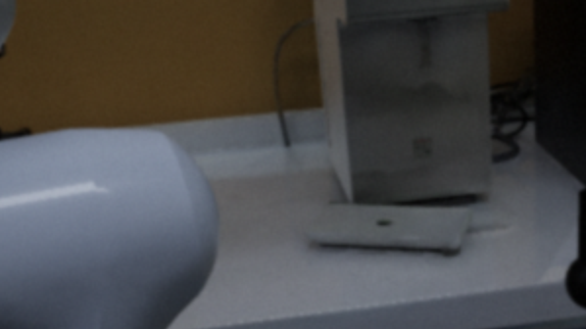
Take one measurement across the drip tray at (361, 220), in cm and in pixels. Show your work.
Physical span: about 18.6 cm
Opposite edges: (309, 224), (466, 230)
Span in pixels = sqrt((466 - 309)^2 + (230 - 224)^2) = 157 px
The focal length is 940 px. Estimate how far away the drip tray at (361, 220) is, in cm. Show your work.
Depth = focal length * physical span / span in pixels = 940 * 18.6 / 157 = 111.4 cm
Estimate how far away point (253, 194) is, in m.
1.288
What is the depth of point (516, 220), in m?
1.154
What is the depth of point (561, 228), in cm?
112.3
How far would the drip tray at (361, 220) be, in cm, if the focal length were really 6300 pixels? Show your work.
Depth = focal length * physical span / span in pixels = 6300 * 18.6 / 157 = 746.4 cm
